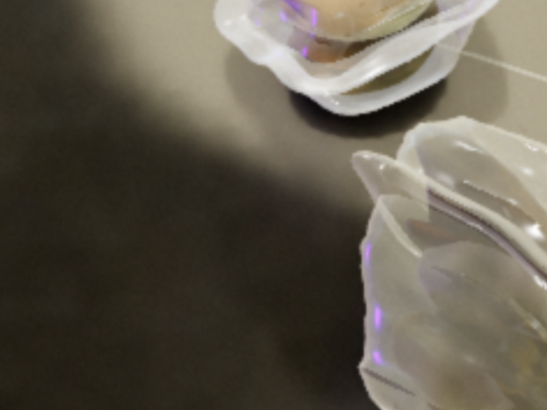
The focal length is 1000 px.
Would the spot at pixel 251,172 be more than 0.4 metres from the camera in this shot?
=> No.
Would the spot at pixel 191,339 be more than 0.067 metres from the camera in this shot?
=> Yes.
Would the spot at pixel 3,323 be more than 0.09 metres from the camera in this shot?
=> Yes.
